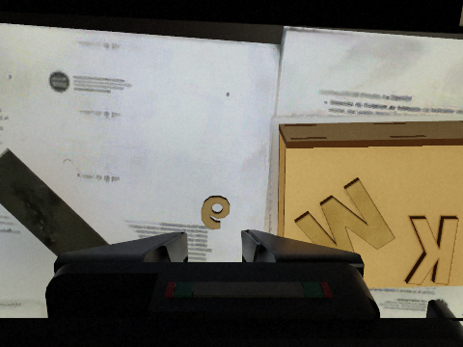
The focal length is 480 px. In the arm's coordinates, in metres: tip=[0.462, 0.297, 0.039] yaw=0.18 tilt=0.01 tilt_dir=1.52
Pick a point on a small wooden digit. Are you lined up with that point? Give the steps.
Small wooden digit: pixel (205, 217)
Where the gripper would land: (218, 210)
Gap right in the image ≈ -0.005 m
Gap up in the image ≈ -0.002 m
Image right, in the arm's axes = (cos(yaw), sin(yaw)) = (cos(0.18), sin(0.18)) = (0.984, 0.179)
Image up, in the arm's axes = (-sin(yaw), cos(yaw)) = (-0.179, 0.984)
Move = gap right × image right + gap up × image up = -0.005 × (0.984, 0.179) + (-0.002) × (-0.179, 0.984) = (-0.005, -0.003) m
Goal = tip + move = (0.462, 0.297) + (-0.005, -0.003) = (0.457, 0.294) m
Length of the move = √((-0.005)² + (-0.003)²) = 0.006 m
Lined up (within 0.02 m)? 0.006 < 0.02, so yes
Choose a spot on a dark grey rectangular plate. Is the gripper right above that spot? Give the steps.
Dark grey rectangular plate: pixel (61, 217)
Where the gripper would land: (218, 210)
Gap right in the image ≈ -0.076 m
Gap up in the image ≈ -0.003 m
Image right, in the arm's axes = (cos(yaw), sin(yaw)) = (cos(0.18), sin(0.18)) = (0.984, 0.179)
Image up, in the arm's axes = (-sin(yaw), cos(yaw)) = (-0.179, 0.984)
Move = gap right × image right + gap up × image up = -0.076 × (0.984, 0.179) + (-0.003) × (-0.179, 0.984) = (-0.074, -0.017) m
Goal = tip + move = (0.462, 0.297) + (-0.074, -0.017) = (0.388, 0.280) m
Length of the move = √((-0.074)² + (-0.017)²) = 0.076 m
Lined up (within 0.02 m)? 0.076 ≥ 0.02, so no
